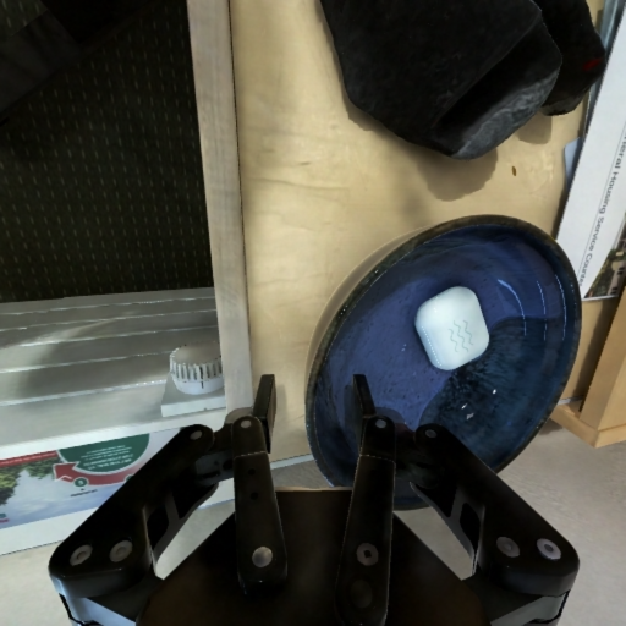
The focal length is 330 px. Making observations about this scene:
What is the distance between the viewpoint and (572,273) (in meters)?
0.194

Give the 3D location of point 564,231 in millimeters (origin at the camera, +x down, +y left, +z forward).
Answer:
(-61, -189, 251)

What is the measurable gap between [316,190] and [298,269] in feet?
0.159

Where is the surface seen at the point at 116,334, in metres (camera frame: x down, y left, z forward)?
(0.031, 0.286, 0.487)

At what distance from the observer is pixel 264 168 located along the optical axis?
18.5 centimetres

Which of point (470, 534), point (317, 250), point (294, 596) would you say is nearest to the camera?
point (294, 596)

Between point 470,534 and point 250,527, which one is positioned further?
point 470,534

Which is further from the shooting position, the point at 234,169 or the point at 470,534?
the point at 234,169

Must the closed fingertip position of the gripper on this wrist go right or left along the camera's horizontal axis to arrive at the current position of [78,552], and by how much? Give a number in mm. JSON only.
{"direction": "left", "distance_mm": 61}

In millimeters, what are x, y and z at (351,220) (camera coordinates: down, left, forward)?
(-58, -24, 210)

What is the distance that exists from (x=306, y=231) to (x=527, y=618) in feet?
0.604

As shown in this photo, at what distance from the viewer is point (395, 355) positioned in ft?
0.790

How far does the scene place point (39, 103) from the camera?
66.4cm

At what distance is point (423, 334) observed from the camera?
22.8cm

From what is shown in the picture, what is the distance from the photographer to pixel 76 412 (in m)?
0.322

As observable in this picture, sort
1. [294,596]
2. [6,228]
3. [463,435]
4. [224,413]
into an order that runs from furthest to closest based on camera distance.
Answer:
[6,228] > [224,413] > [463,435] > [294,596]

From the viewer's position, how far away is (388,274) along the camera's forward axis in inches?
8.31

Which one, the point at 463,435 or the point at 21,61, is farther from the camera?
the point at 21,61

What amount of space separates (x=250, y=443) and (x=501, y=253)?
0.591 ft

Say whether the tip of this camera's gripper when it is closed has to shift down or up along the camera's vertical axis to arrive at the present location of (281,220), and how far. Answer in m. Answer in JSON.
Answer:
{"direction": "up", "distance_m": 0.095}

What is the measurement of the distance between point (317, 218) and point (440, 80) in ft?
0.300

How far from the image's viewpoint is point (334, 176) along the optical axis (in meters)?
0.198

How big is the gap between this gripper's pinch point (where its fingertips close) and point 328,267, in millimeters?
78

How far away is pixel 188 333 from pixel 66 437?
221 mm

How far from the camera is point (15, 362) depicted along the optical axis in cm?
40.9

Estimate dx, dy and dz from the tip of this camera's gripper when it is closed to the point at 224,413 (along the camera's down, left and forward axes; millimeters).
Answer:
(59, 88, 147)

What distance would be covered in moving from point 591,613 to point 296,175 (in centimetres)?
41.8
